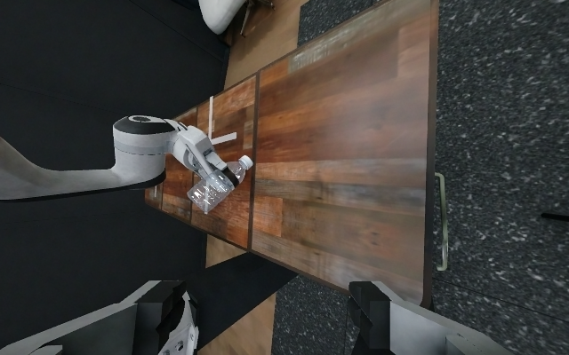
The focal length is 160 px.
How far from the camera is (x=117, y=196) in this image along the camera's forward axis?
4.628ft

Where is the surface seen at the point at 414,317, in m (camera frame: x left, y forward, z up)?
(-0.046, 0.058, -0.050)

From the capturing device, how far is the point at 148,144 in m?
0.372

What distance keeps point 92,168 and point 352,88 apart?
189.4 cm

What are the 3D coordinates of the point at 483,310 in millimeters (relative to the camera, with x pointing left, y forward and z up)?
(-805, 666, -539)

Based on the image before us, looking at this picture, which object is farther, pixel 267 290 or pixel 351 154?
pixel 267 290

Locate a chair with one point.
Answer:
(219, 14)

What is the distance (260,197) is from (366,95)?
37.7 cm

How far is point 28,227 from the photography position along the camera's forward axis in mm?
1087

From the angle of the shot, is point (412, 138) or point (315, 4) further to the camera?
point (315, 4)

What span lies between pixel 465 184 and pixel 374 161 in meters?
0.725

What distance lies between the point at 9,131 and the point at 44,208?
50.6cm

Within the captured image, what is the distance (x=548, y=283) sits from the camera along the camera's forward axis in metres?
0.579

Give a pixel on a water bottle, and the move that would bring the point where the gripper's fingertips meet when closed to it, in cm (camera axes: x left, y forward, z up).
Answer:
[235, 175], offset (10.4, 29.0, 6.2)

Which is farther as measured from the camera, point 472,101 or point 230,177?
point 472,101

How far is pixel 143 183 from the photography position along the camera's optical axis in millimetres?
406

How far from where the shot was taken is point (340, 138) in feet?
1.201

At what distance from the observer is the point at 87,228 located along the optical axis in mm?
1287

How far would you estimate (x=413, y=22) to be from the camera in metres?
0.293
